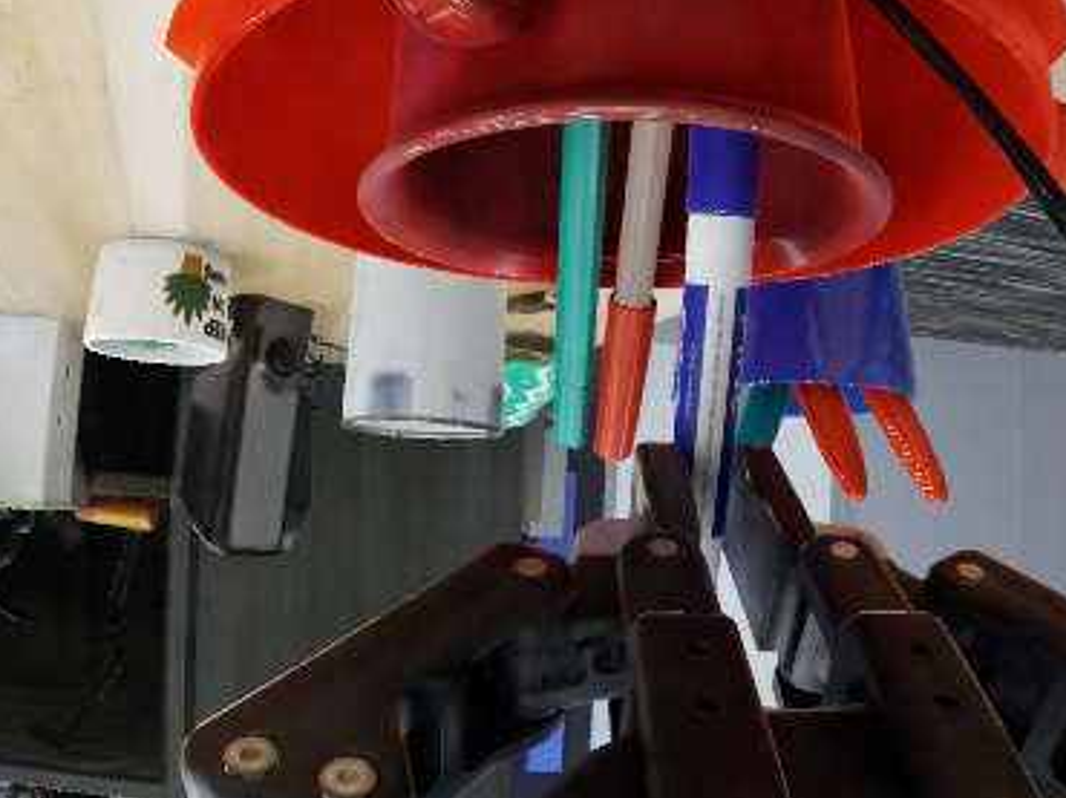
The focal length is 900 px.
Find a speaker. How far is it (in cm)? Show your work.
Position in the image: (263, 393)
Edges: (226, 555), (261, 294)
Size in the image = sqrt((261 - 226)^2 + (555 - 294)^2) = 263 px
Real size: about 17.0 cm
Depth = focal length * real size / size in the image = 900 * 17.0 / 263 = 58.2 cm
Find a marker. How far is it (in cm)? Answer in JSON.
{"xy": [707, 393], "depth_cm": 15.4}
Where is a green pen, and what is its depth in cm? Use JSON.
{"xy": [592, 197], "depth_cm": 17.0}
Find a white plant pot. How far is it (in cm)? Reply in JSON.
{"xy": [168, 275], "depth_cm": 44.2}
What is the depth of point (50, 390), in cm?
64.9
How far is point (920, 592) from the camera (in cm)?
11.9
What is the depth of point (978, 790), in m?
0.070
